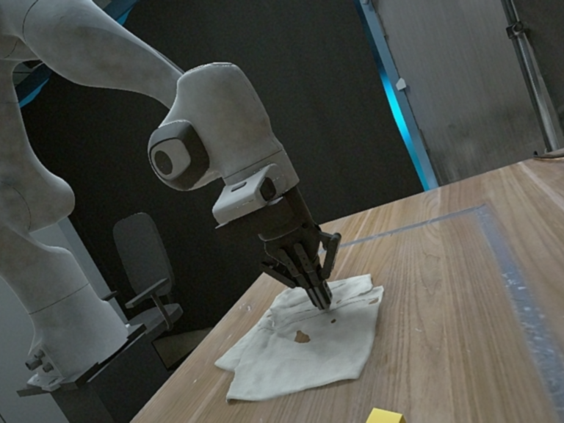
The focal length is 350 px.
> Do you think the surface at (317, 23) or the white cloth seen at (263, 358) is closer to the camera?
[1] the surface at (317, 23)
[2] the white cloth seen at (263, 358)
[2] the white cloth seen at (263, 358)
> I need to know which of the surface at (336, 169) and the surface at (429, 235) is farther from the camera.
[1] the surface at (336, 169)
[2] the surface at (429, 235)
[1] the surface at (336, 169)
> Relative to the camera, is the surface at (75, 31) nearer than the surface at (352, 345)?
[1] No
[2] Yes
[1] No
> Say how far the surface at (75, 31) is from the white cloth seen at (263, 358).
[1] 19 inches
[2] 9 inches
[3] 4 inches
[1] 19 inches
